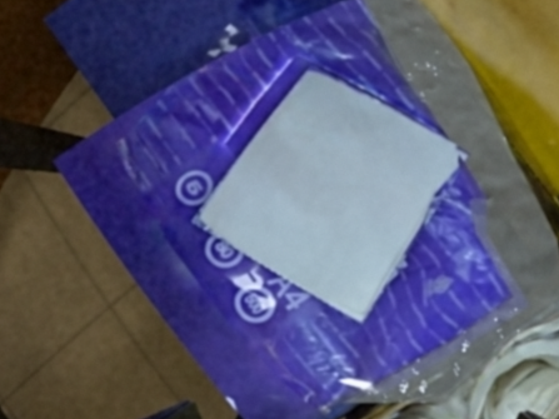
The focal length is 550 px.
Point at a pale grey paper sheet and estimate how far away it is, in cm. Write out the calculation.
Location: (319, 193)
Edge pixels: (280, 275), (383, 103)
Apparent size = √((383 - 280)² + (275 - 103)²) = 200 px
Real size ≈ 20.4 cm
Distance = focal length · real size / apparent size = 550 · 20.4 / 200 = 56.1 cm
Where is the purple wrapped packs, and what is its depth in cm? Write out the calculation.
Location: (440, 312)
Edge pixels: (172, 331), (495, 116)
Apparent size = √((495 - 172)² + (331 - 116)²) = 388 px
Real size ≈ 40.9 cm
Distance = focal length · real size / apparent size = 550 · 40.9 / 388 = 58.0 cm
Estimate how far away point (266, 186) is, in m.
0.54
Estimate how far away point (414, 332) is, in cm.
56.0
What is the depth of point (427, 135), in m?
0.55
